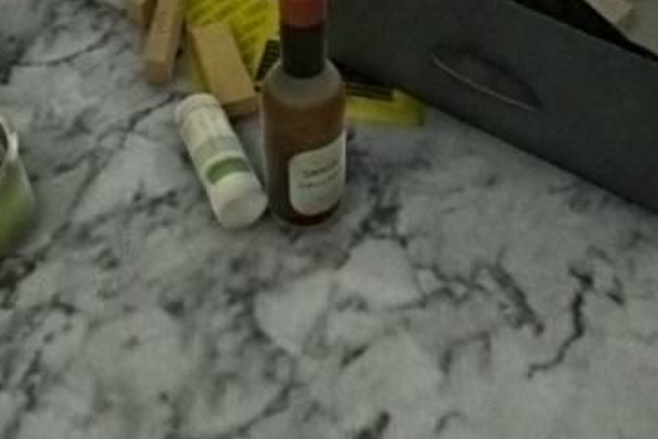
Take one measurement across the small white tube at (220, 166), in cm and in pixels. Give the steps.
Actual span ≈ 3.0 cm
Endpoints: (200, 177), (244, 155)
Span in the image = √((244 − 200)² + (177 − 155)²) = 49 px
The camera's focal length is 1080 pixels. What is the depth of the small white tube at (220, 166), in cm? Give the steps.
Distance = focal length × actual span ÷ span in the image = 1080 × 3.0 ÷ 49 = 66.1 cm
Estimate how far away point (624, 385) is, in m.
0.59
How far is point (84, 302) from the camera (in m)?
0.62
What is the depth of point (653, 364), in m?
0.60
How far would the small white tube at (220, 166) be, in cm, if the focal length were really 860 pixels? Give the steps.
Distance = focal length × actual span ÷ span in the image = 860 × 3.0 ÷ 49 = 52.7 cm
